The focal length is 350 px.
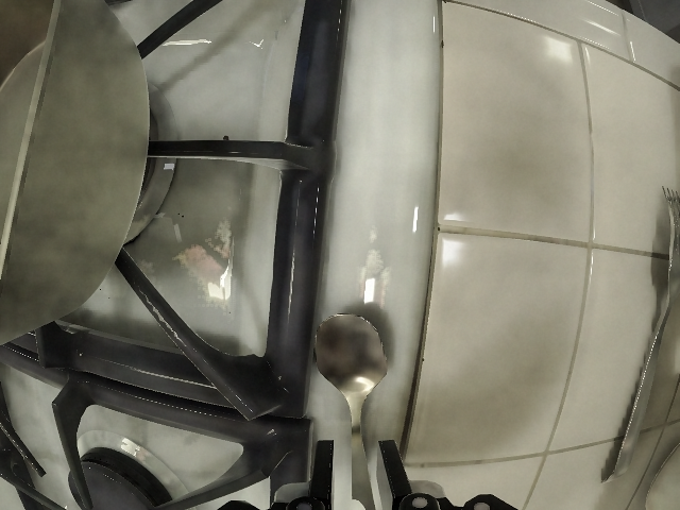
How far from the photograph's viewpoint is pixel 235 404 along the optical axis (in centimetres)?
12.2

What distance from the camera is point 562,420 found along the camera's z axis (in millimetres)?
141

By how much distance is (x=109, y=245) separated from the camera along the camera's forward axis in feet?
0.329

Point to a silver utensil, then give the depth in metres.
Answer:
(632, 434), 0.134 metres

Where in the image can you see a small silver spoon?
[342,346]

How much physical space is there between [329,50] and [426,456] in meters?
0.188

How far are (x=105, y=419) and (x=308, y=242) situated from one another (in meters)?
0.190

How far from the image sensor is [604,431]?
142 mm

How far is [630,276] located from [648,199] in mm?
44

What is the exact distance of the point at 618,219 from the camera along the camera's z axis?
13.5 cm

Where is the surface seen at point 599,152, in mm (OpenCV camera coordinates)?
(128, -51, 133)

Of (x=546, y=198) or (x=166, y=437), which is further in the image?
(x=166, y=437)

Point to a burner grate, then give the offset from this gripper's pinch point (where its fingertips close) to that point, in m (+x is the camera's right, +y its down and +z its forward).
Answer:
(217, 379), offset (-0.053, -0.038, -0.008)

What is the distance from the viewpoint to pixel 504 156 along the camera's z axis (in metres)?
0.134

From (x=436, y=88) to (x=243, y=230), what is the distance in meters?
0.114

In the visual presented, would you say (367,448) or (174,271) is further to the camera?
(174,271)

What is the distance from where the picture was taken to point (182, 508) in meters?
0.127

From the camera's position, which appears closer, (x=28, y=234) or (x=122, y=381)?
(x=28, y=234)

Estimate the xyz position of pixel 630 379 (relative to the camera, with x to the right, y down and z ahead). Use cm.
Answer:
(16.5, 7.1, 14.0)

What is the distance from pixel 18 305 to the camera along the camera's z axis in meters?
0.064
